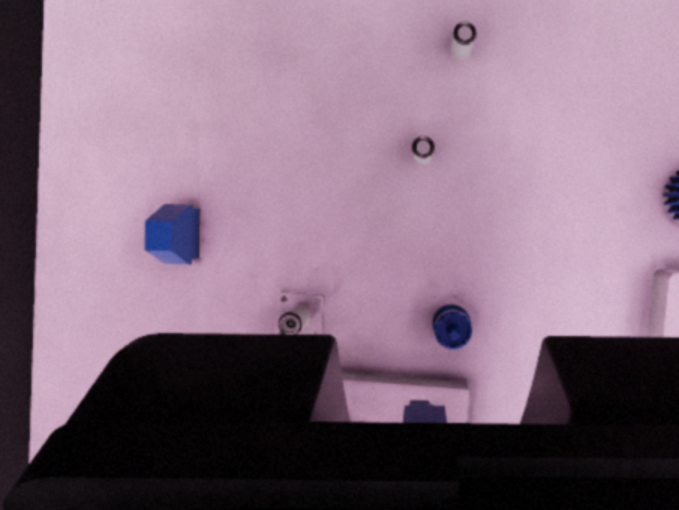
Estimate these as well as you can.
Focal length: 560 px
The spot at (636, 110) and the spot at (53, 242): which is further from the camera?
The spot at (53, 242)

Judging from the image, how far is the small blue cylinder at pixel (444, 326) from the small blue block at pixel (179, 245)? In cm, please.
9.5 centimetres

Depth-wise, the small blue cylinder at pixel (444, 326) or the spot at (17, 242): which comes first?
The small blue cylinder at pixel (444, 326)

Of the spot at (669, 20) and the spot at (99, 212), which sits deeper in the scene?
The spot at (99, 212)

